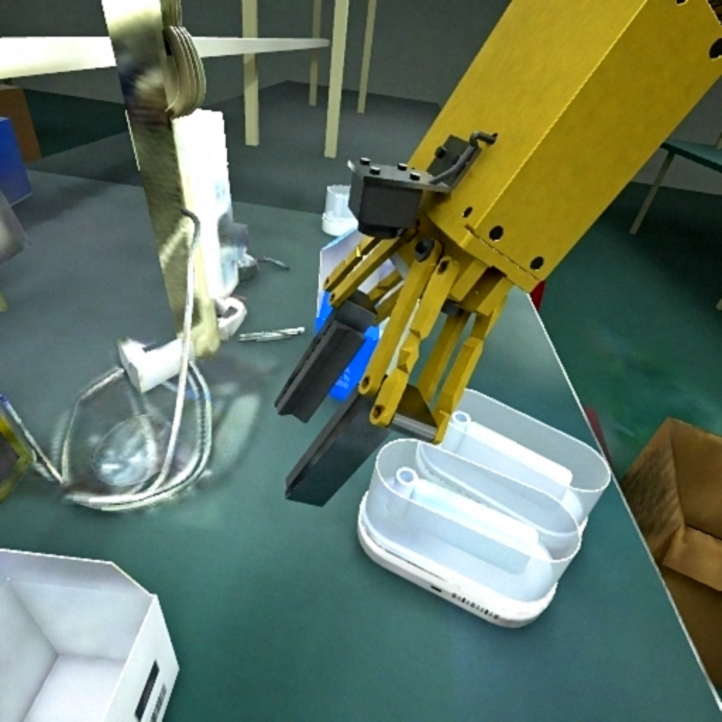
[INFO] the translucent white container at (464,539) camera depth: 34.3 centimetres
[INFO] estimated depth of the white slab at (217,279): 53.6 centimetres
[INFO] Euclidean the white angular block at (133,361)–the translucent white container at (464,539): 42.3 centimetres
[INFO] direct distance the translucent bag at (138,443)–the surface at (43,195): 87.0 centimetres
